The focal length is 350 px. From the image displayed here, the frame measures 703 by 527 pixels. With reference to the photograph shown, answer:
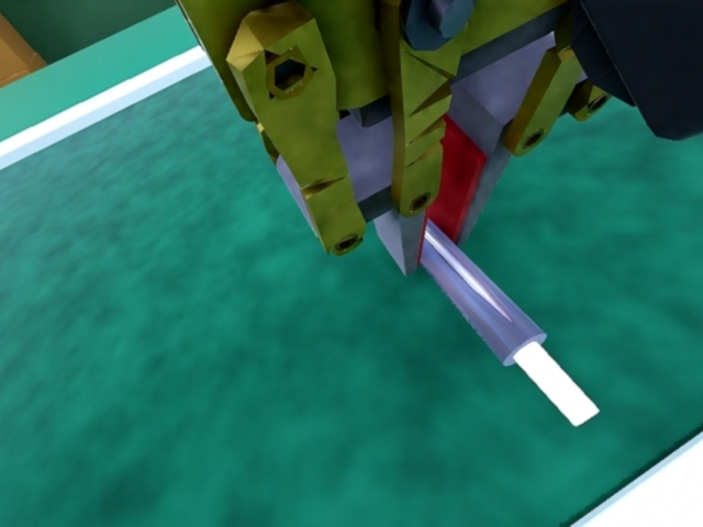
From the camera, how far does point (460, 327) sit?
0.149m

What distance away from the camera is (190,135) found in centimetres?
31.8

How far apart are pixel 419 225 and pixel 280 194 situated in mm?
148

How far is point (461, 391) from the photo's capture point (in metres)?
0.134

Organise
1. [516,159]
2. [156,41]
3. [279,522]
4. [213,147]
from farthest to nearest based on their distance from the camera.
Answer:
[156,41] → [213,147] → [516,159] → [279,522]

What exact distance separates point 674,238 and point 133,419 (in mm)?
253

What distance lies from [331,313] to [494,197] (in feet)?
0.349

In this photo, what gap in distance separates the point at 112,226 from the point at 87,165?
127 millimetres

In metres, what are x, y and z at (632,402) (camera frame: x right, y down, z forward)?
(0.095, 0.047, 0.119)

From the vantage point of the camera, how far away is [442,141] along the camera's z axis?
10.5cm

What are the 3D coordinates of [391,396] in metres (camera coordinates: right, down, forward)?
(0.016, 0.053, 0.139)

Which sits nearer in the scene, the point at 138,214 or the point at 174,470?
the point at 174,470

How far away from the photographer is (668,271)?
0.465 ft

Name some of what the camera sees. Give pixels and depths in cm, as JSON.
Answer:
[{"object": "clear tube", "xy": [503, 321], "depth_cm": 10.9}]

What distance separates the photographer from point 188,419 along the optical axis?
154 mm

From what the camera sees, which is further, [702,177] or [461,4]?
[702,177]

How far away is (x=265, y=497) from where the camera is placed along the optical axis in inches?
5.07

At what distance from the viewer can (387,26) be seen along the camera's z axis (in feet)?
0.143
